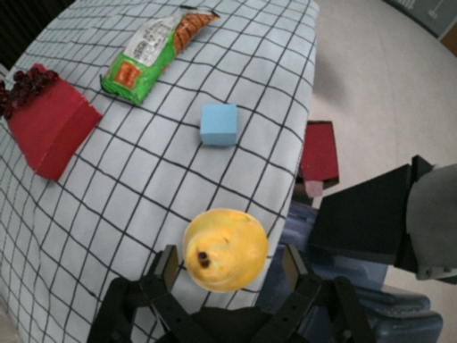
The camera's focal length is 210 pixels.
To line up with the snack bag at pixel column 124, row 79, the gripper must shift left.
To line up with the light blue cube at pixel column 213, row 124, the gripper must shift left.
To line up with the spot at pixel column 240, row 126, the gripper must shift right.
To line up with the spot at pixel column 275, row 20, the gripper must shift right.
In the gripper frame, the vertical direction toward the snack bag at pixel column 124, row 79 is up.
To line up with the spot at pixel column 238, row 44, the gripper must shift right.
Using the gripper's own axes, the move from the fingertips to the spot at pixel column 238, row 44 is 1.4 centimetres right, 22.0 centimetres up and 18.2 centimetres forward.
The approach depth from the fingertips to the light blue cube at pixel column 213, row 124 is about 6.9 centimetres.
